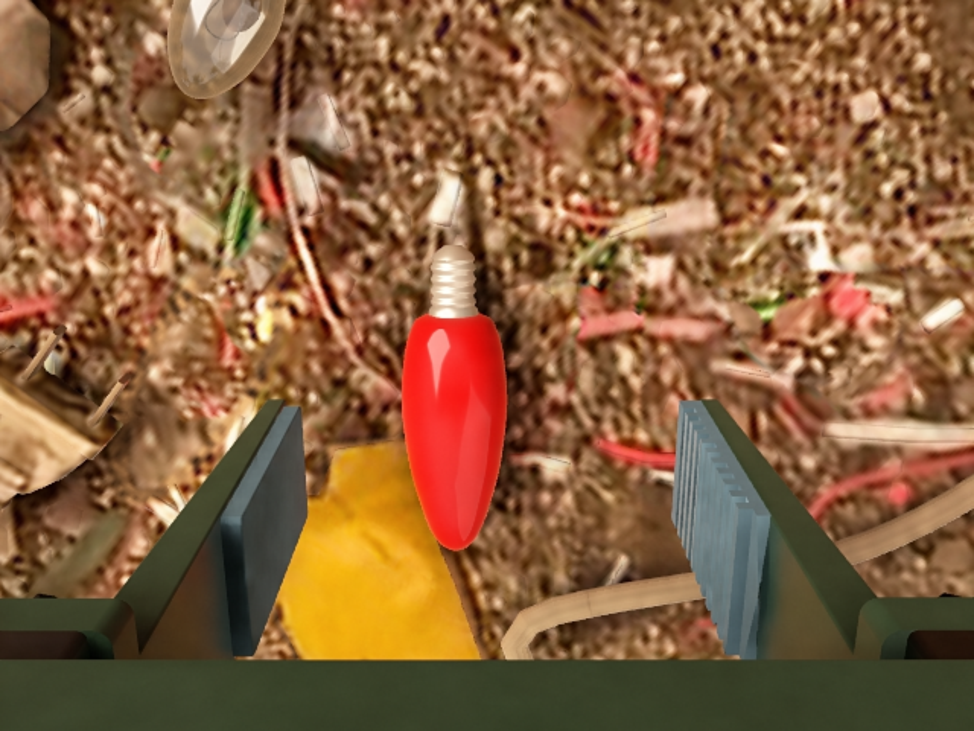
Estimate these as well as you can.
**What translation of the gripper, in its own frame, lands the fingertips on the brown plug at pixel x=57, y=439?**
10.0 centimetres to the left; 1.2 centimetres down; 3.9 centimetres forward.

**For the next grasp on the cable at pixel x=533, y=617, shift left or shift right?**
Right.

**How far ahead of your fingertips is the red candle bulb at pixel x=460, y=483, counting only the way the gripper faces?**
3.0 centimetres.

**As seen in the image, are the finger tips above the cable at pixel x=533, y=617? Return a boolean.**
True.

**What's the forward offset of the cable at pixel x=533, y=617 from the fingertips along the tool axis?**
4.1 centimetres.

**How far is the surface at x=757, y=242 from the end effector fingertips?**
8.8 centimetres.

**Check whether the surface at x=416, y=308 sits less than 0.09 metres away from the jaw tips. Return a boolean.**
True

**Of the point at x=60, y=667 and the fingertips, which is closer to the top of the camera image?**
The fingertips.

